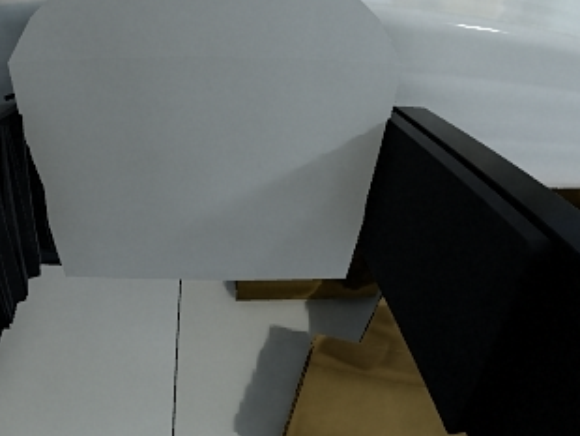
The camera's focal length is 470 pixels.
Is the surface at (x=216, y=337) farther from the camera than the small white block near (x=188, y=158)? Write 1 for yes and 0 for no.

1

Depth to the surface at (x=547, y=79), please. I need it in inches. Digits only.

4.0

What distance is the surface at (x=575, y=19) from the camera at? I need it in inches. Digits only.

4.4

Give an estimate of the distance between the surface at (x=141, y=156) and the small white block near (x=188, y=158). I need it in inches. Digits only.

0.3

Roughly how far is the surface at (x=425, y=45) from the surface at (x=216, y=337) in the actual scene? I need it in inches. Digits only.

26.3

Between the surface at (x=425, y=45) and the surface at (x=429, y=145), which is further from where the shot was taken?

surface at (x=425, y=45)

